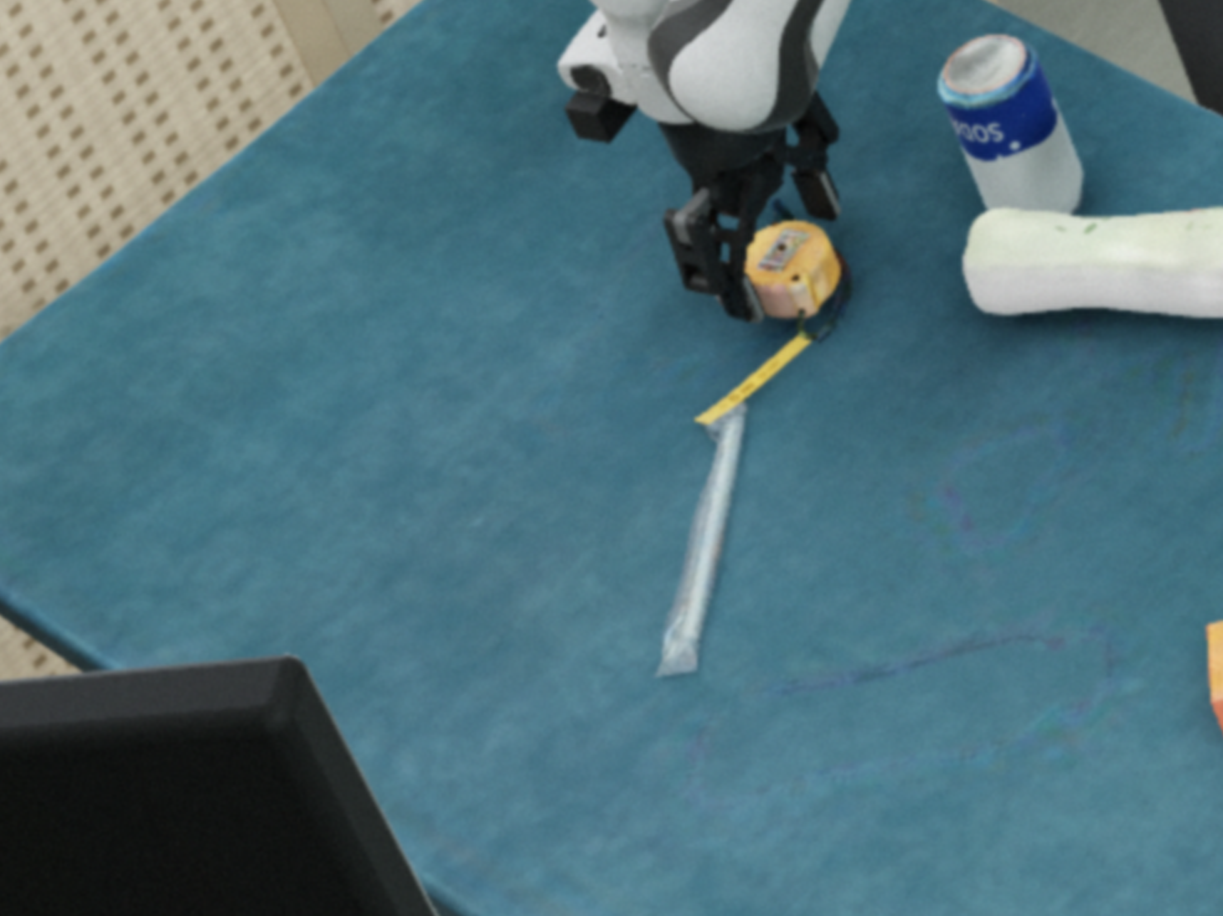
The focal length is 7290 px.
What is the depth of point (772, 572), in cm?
432.4
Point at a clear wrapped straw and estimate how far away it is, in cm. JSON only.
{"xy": [710, 522], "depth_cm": 435.6}
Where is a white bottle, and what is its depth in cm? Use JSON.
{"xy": [1030, 259], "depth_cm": 436.9}
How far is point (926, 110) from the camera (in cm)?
458.9
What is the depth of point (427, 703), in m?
4.340
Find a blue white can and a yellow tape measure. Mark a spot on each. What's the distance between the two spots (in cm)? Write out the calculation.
Blue white can: pixel (1010, 98), depth ≈ 439.7 cm
Yellow tape measure: pixel (777, 271), depth ≈ 447.1 cm
Offset across the image ≈ 17.4 cm
Depth offset = 447.1 - 439.7 = 7.4 cm
Total distance = √(offset across the image² + depth offset²) = √(17.4² + 7.4²) = 18.9 cm
